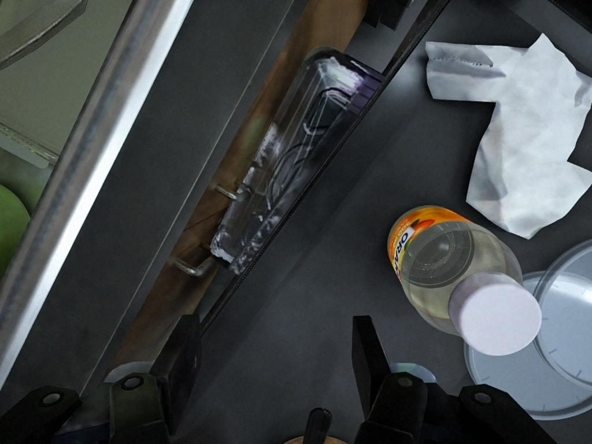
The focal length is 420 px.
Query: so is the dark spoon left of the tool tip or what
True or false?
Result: false
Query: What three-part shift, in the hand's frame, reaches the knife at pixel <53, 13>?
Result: left by 218 mm, up by 166 mm, forward by 280 mm
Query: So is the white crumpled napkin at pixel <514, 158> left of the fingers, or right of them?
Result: right
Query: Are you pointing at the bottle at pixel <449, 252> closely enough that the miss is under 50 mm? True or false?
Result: false
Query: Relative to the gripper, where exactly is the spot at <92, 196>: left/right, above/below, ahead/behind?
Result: left by 136 mm, up by 23 mm, forward by 143 mm
